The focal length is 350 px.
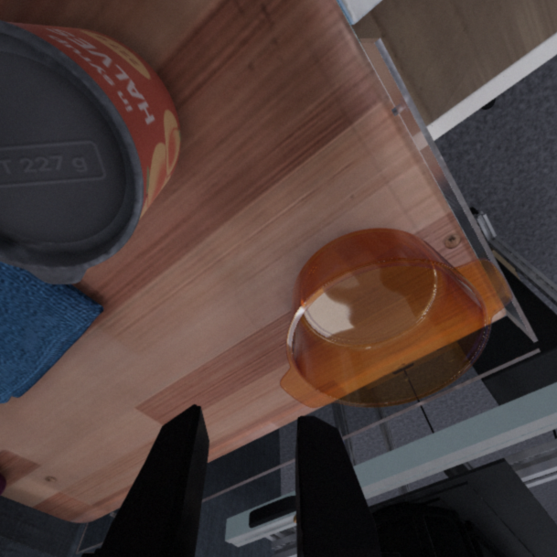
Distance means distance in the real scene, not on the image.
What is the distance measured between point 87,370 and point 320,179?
17.8 centimetres

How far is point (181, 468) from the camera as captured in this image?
0.300 feet

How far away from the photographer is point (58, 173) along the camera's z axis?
0.101 m

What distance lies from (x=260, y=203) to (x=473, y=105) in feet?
0.619

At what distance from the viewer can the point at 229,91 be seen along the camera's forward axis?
13.4cm

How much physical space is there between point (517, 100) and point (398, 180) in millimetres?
735

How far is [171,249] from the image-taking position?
0.171m

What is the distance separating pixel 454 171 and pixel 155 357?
76.1 cm

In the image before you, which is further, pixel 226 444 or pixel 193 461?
pixel 226 444

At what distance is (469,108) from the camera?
24.8 centimetres

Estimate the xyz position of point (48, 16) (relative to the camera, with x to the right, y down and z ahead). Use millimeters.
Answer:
(-79, -90, 121)

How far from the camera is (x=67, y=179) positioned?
0.102m

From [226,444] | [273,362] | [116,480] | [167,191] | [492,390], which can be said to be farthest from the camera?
[492,390]

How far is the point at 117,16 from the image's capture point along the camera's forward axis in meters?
0.121

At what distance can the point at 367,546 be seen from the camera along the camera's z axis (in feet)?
0.254

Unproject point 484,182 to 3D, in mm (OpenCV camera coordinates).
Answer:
(447, -209, 776)

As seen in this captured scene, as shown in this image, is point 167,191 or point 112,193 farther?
point 167,191

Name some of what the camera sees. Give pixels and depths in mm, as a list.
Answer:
- orange container (415, 337): 195 mm
